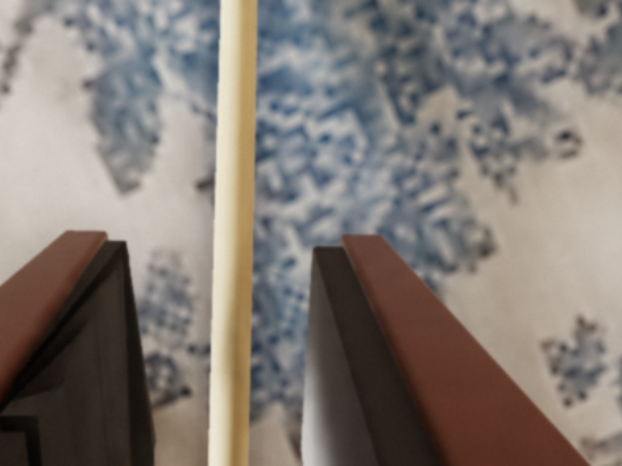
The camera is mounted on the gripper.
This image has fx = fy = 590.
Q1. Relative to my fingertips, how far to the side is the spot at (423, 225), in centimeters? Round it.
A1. right by 3 centimeters

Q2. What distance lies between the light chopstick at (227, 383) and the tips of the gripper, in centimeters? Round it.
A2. 1 centimeter

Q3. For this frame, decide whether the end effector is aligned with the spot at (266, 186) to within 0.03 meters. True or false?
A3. true

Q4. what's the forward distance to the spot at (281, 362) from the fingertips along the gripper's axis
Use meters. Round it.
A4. 0.02 meters

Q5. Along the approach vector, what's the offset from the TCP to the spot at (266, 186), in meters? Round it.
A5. 0.03 meters

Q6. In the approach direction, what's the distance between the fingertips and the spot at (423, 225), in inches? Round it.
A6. 1 inch

